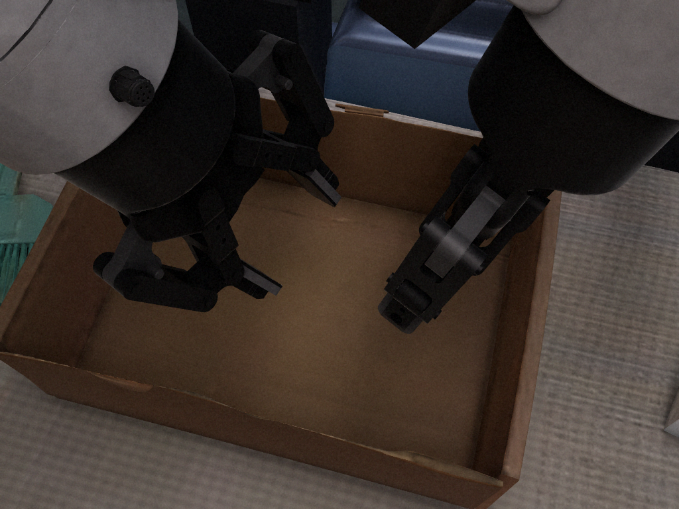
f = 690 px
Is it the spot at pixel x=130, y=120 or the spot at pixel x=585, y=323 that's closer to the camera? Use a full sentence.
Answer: In this photo, of the spot at pixel x=130, y=120 and the spot at pixel x=585, y=323, the one closer to the camera is the spot at pixel x=130, y=120.
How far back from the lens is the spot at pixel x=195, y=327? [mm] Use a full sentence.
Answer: The spot at pixel x=195, y=327 has a depth from the camera of 593 millimetres.
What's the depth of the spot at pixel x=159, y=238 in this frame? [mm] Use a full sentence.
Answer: In this image, the depth of the spot at pixel x=159, y=238 is roughly 302 millimetres.
